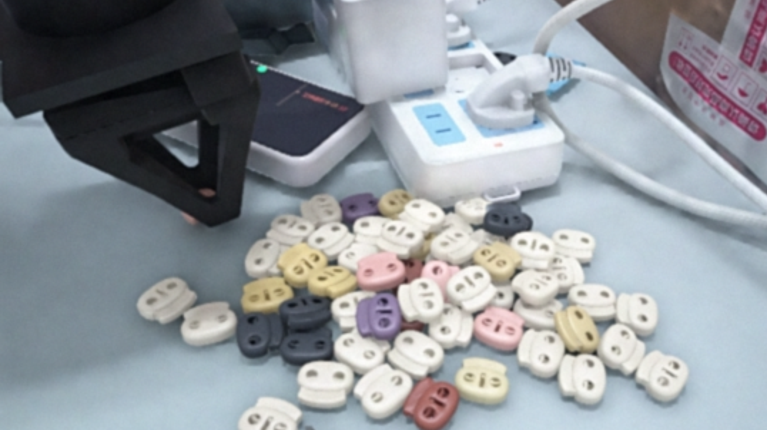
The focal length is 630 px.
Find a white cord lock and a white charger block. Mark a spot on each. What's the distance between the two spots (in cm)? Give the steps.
White cord lock: at (418, 355), depth ≈ 22.9 cm
White charger block: at (384, 60), depth ≈ 29.5 cm
Gap in the image plane ≈ 13.0 cm
Depth gap = 29.5 − 22.9 = 6.6 cm
Straight-line distance = √(gap in the image plane² + depth gap²) = √(13.0² + 6.6²) = 14.6 cm
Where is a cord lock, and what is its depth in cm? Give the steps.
Position in the image: (367, 360)
Opposite edges: (337, 339), (383, 362)
Apparent size = √((383 − 337)² + (362 − 339)²) = 51 px
Actual size ≈ 1.9 cm
Distance = focal length × actual size / apparent size = 630 × 1.9 / 51 = 23.5 cm
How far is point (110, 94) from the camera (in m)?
0.207
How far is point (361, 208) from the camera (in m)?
0.283
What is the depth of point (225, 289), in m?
0.253
